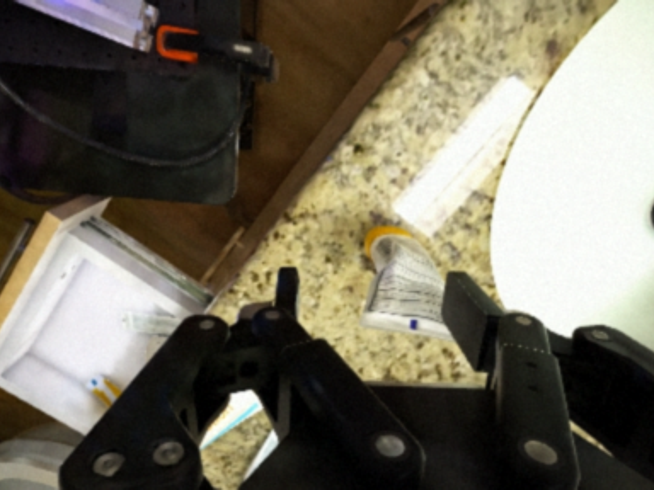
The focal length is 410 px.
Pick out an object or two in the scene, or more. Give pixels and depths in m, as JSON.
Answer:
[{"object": "drawer", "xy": [38, 330], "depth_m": 0.521}]

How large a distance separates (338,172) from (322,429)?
282 mm

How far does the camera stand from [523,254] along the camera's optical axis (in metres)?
0.510

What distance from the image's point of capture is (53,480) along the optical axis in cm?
98.6

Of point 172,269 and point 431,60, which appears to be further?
point 172,269

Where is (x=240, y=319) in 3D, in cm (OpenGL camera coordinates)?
(-2.7, -2.3, -12.7)

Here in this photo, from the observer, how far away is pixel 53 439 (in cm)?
106.0

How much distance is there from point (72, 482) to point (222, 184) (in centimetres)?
42.0

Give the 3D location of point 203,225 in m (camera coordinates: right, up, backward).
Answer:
(-0.375, 0.059, -1.215)

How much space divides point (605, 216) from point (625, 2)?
237 mm

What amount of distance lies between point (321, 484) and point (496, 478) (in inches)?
1.22

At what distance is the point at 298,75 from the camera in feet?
3.568

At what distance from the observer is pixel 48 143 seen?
17.27 inches

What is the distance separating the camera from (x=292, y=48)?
1065mm

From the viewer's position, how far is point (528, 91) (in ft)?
1.092

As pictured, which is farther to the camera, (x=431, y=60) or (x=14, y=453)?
(x=14, y=453)

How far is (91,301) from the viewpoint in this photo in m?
0.517

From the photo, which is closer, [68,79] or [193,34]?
[193,34]
